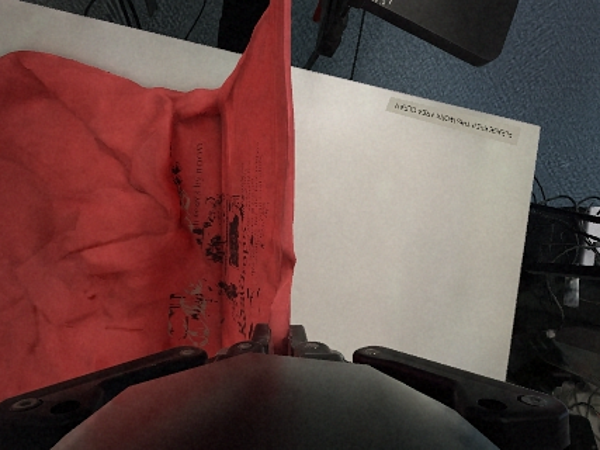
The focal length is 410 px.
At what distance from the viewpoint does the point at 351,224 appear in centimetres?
47.4

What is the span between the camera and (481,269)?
511 millimetres

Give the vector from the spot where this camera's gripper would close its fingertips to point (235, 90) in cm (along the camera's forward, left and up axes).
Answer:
(20.4, 5.2, 18.2)

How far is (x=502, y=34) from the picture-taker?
18.55 inches

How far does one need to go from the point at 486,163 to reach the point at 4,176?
1.774 ft

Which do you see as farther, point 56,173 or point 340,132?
point 340,132

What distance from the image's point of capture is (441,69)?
1327 mm

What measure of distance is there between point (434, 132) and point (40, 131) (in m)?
0.438

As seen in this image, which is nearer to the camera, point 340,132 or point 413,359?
point 413,359

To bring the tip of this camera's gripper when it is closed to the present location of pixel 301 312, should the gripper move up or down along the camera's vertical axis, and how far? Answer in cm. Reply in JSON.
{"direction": "down", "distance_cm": 4.5}

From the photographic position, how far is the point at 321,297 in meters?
0.465

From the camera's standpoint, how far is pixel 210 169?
16.99 inches

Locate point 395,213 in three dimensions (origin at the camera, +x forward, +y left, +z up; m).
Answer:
(0.487, -0.113, 0.014)

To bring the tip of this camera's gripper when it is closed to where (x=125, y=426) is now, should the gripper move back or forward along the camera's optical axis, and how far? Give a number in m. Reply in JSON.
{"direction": "back", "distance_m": 0.146}

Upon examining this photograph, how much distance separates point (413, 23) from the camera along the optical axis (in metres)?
0.445

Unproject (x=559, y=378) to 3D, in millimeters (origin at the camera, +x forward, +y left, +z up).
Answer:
(1295, -801, -475)

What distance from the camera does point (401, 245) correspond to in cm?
48.8

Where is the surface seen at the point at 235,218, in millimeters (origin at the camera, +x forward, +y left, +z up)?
(390, 63, 6)

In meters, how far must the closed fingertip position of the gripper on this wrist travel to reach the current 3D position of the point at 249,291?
0.182

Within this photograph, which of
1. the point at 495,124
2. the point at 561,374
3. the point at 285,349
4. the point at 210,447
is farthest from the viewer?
the point at 561,374

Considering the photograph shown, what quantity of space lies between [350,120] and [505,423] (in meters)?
0.424

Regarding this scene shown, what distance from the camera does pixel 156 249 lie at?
16.31 inches

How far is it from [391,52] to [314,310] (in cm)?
107.7

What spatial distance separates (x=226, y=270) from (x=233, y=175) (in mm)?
103

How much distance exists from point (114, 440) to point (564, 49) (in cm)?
178.0

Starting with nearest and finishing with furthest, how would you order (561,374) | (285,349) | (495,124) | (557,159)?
(285,349) → (495,124) → (561,374) → (557,159)

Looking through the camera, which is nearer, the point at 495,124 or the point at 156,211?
the point at 156,211
